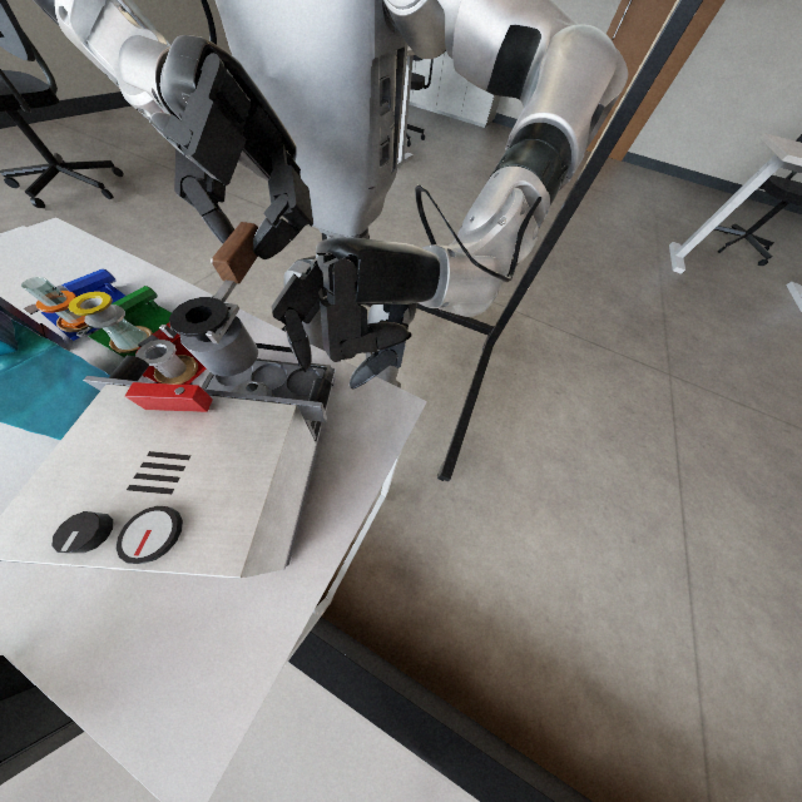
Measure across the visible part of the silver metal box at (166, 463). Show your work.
Real span ≈ 12.5 cm
Edges: (158, 572), (172, 383)
Apparent span = √((172 - 158)² + (572 - 383)²) = 190 px
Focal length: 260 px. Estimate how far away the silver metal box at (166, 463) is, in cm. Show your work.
Depth = focal length × real span / apparent span = 260 × 12.5 / 190 = 17.1 cm
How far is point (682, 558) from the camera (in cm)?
100.6
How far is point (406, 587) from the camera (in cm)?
86.2
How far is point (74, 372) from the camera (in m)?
0.28
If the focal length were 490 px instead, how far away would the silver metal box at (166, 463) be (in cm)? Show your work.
Depth = focal length × real span / apparent span = 490 × 12.5 / 190 = 32.2 cm
